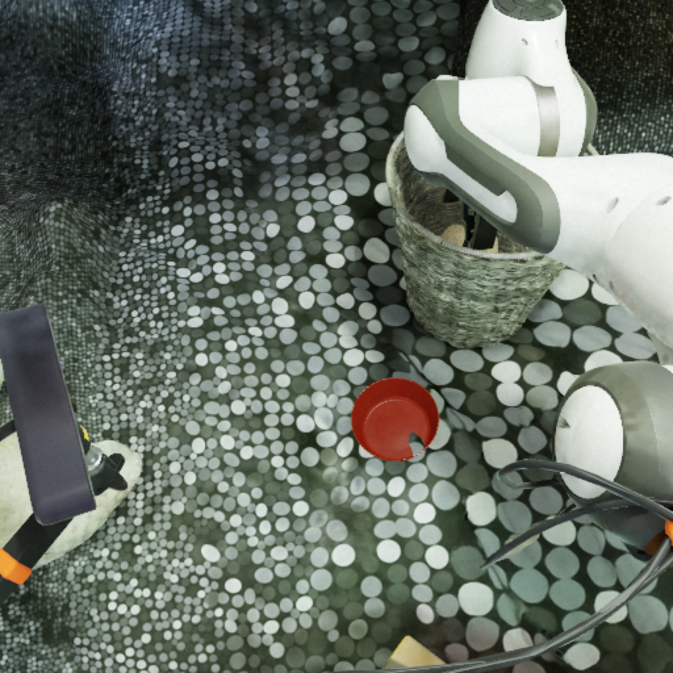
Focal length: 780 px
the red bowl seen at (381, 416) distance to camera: 1110 millimeters
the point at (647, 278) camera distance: 515 millimeters
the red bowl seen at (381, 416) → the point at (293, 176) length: 477 millimeters
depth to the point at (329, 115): 1419 millimeters
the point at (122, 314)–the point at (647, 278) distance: 929 millimeters
